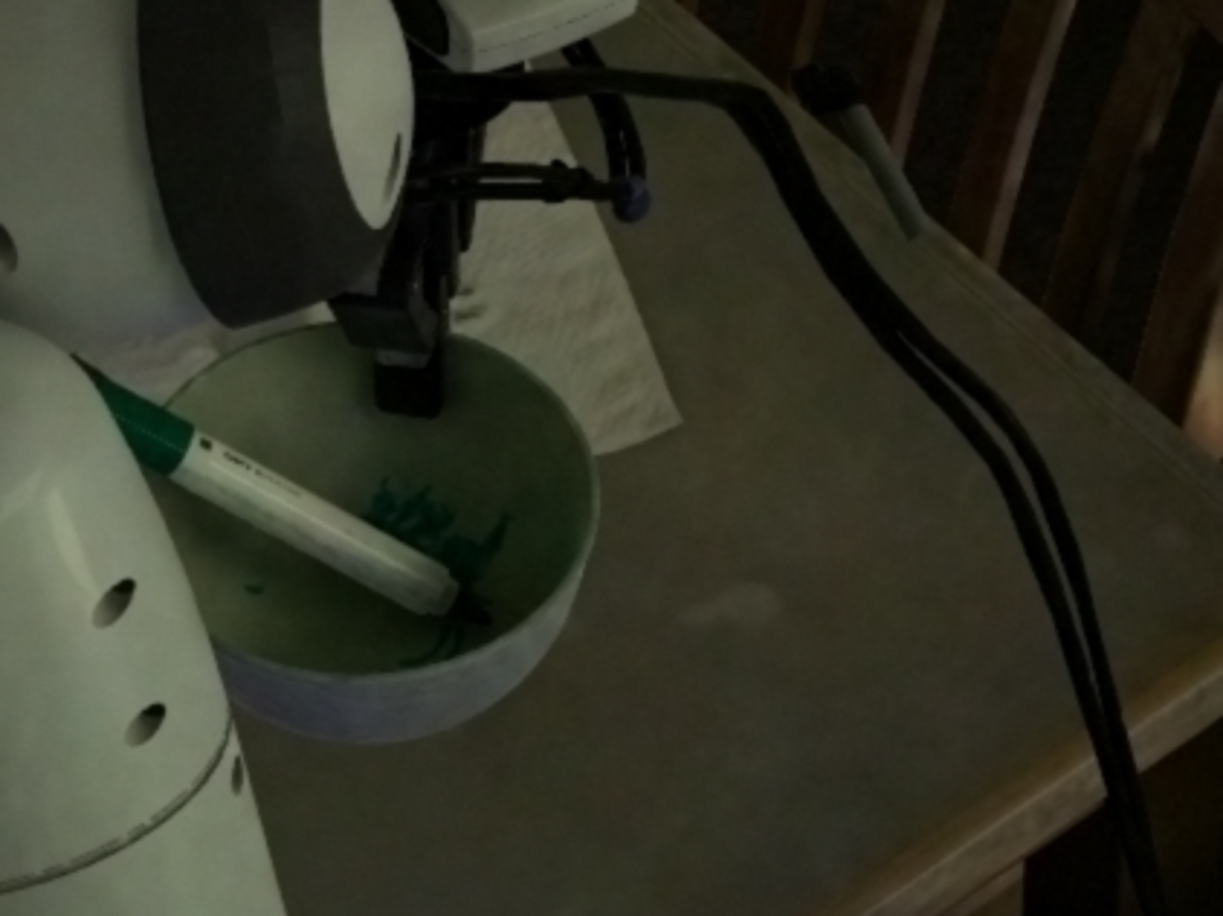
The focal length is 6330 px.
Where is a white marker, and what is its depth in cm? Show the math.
Pixel: (265, 511)
Endpoints: (185, 455), (492, 621)
Apparent size = sqrt((492 - 185)**2 + (621 - 455)**2) = 349 px
Physical size ~ 11.9 cm
Distance = focal length * physical size / apparent size = 6330 * 11.9 / 349 = 215.8 cm
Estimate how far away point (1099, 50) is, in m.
3.396
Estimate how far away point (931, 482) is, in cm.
222.8
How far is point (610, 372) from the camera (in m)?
2.273
